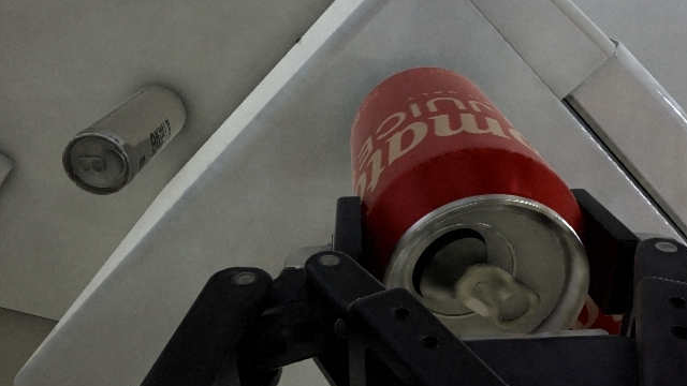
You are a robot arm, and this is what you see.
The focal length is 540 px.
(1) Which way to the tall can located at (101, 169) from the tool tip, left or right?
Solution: Left.
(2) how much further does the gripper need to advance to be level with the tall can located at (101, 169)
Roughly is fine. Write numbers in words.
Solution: Twenty-seven centimetres.
